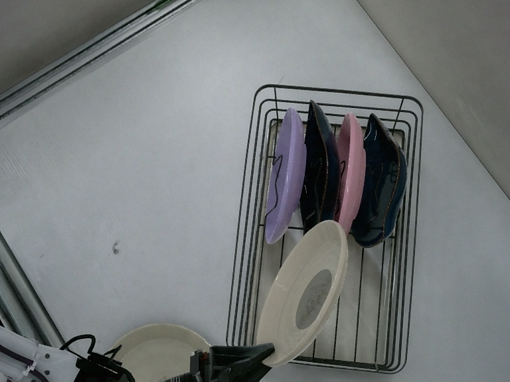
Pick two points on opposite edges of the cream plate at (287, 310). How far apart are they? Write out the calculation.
Physical size ≈ 19.7 cm
Edge pixels: (268, 366), (339, 224)
Size in the image = √((339 − 268)² + (366 − 224)²) = 159 px
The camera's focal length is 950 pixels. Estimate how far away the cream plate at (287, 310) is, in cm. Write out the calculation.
Distance = focal length × physical size ÷ size in the image = 950 × 19.7 ÷ 159 = 117.7 cm
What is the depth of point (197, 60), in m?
1.585
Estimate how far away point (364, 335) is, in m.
1.433
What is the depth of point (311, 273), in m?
1.249
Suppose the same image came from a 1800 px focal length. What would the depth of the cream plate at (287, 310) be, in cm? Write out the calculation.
Distance = focal length × physical size ÷ size in the image = 1800 × 19.7 ÷ 159 = 223.0 cm
